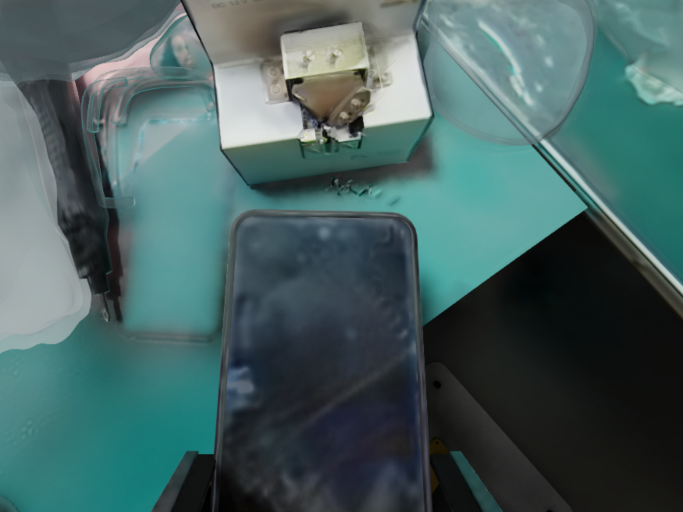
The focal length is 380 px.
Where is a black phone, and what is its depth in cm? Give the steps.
Position in the image: (323, 351)
Edges: (217, 401), (426, 401)
Span in the image = 426 - 217 = 209 px
Real span ~ 7.9 cm
Distance from the camera = focal length * real span / span in the image = 380 * 7.9 / 209 = 14.4 cm
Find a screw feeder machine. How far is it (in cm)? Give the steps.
Position in the image: (275, 20)
Edges: (187, 15), (422, 15)
Span in the image = 422 - 187 = 235 px
Real span ~ 12.5 cm
Distance from the camera = focal length * real span / span in the image = 380 * 12.5 / 235 = 20.2 cm
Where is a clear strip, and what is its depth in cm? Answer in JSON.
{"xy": [193, 74], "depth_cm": 29.8}
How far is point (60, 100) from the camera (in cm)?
28.9
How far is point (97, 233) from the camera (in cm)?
27.7
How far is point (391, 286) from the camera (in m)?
0.157
